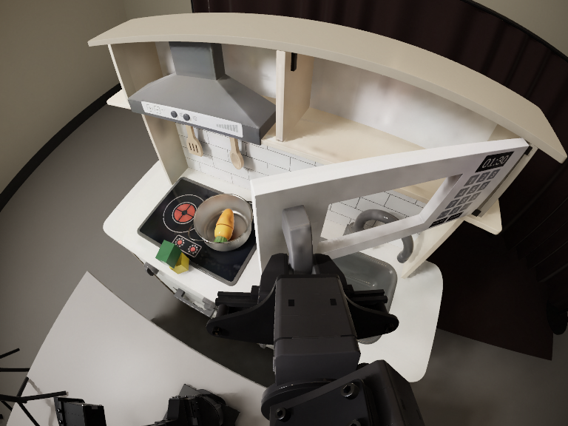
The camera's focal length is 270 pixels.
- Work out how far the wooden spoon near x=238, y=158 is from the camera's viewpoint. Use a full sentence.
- Looking through the camera, the wooden spoon near x=238, y=158 is about 0.516 meters away.
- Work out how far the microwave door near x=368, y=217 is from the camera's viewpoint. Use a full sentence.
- Looking through the camera, the microwave door near x=368, y=217 is about 0.219 meters away.
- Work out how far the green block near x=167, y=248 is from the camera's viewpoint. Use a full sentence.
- Looking through the camera, the green block near x=167, y=248 is about 0.446 meters away.
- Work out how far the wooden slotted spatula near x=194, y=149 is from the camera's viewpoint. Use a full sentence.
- Looking through the camera, the wooden slotted spatula near x=194, y=149 is about 0.560 meters away.
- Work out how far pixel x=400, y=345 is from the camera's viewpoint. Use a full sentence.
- Looking through the camera, pixel x=400, y=345 is about 0.427 meters away.
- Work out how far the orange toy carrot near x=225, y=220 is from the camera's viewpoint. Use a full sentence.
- Looking through the camera, the orange toy carrot near x=225, y=220 is about 0.528 meters away.
